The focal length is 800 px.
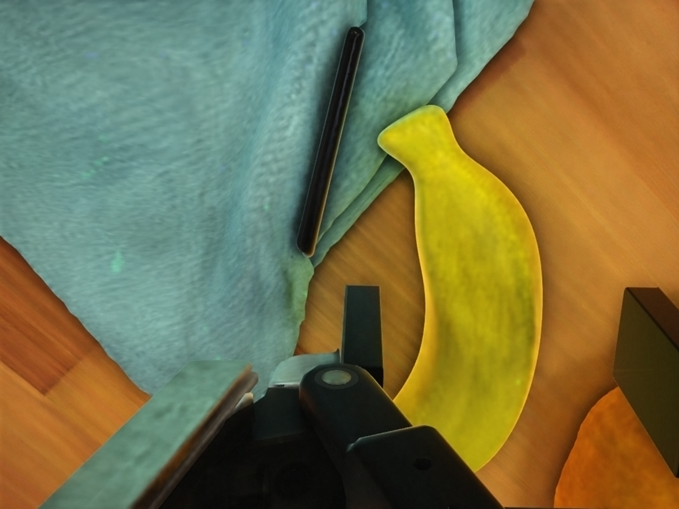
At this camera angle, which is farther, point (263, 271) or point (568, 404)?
point (568, 404)

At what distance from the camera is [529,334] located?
0.173m

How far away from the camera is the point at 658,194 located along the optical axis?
192mm

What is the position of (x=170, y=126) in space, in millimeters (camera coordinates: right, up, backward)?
(-38, 29, -179)

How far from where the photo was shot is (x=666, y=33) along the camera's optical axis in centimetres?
17.9

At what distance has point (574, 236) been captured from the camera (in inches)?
7.73

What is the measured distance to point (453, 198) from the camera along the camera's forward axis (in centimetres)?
16.7

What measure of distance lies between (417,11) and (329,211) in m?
0.049

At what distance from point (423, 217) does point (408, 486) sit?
0.285 ft

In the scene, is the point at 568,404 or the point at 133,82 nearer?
the point at 133,82

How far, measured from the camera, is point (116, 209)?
18.1cm

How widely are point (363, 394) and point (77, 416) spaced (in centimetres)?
12.5

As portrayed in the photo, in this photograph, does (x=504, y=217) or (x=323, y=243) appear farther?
(x=323, y=243)

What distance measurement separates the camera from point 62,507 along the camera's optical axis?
3.45 inches

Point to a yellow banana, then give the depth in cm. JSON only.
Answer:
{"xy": [470, 233], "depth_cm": 16.6}

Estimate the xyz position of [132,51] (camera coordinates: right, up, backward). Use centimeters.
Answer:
(-4.5, 4.4, -17.4)

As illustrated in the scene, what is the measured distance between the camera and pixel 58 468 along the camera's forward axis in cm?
22.2

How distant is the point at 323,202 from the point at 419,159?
22 mm
